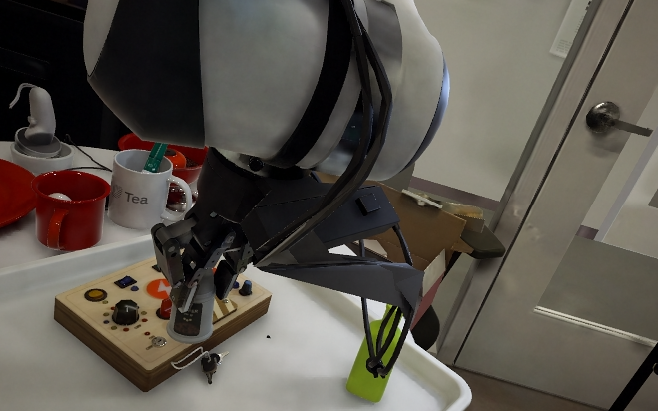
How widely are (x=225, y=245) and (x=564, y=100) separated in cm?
126.4

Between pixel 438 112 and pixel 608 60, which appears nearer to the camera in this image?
pixel 438 112

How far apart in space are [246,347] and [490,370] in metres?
1.441

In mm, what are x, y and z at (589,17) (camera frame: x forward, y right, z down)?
(1324, 689, -498)

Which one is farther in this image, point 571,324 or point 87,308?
point 571,324

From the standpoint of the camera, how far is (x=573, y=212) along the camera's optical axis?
1.515 meters

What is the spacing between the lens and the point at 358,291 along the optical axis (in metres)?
0.303

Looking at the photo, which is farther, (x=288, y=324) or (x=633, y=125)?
(x=633, y=125)

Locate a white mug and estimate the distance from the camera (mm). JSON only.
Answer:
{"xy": [129, 198], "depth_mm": 730}

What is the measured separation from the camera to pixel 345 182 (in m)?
0.223

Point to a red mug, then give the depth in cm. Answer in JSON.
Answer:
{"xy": [71, 219], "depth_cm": 64.6}

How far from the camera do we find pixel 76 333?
53.4cm

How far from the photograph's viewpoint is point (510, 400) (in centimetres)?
173.3

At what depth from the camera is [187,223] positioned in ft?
1.309

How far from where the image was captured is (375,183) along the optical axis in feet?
3.965

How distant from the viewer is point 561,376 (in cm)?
176.1

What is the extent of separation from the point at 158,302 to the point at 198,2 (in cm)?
45.0

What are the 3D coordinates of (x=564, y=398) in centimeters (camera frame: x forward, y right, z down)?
(181.8, 86.6, 71.0)

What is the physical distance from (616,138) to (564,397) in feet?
3.197
